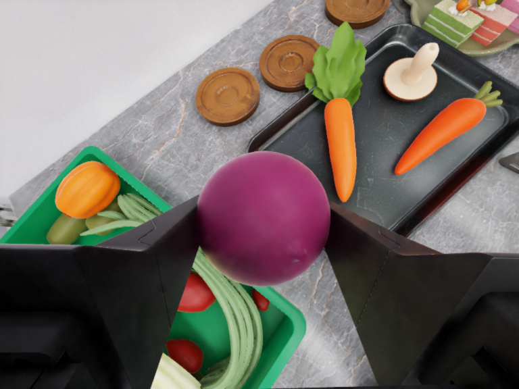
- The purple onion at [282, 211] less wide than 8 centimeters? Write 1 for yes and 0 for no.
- 1
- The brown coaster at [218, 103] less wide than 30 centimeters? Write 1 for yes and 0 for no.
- 1
